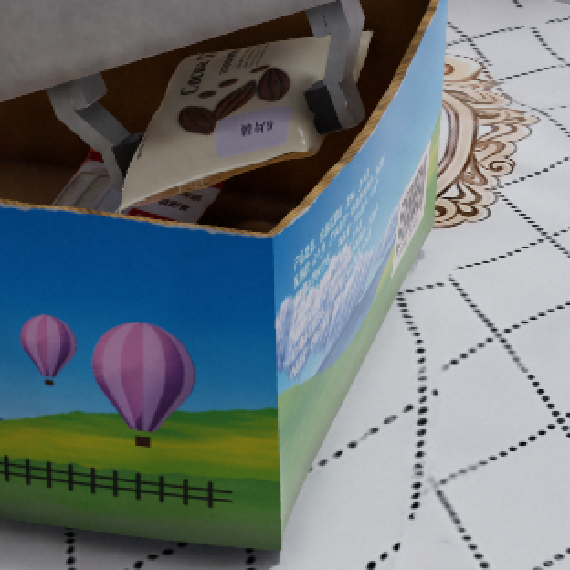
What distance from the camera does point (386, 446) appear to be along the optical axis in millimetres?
748

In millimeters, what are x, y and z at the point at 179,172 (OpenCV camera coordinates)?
(-38, -41, 786)

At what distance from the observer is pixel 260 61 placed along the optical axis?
83.3 centimetres

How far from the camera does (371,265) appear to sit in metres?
0.77

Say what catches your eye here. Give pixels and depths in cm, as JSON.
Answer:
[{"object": "cream white snack packet", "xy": [218, 101], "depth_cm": 81.2}]

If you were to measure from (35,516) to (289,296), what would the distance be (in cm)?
11.6

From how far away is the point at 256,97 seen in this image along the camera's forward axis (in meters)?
0.80

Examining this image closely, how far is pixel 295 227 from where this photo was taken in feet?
2.13

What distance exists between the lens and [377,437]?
2.471ft

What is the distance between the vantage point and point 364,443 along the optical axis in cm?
74.9

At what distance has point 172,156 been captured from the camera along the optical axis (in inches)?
31.05

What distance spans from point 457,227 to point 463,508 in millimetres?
238

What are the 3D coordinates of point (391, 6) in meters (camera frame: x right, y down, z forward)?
(0.042, -0.110, 0.857)

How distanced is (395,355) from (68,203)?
0.506 ft
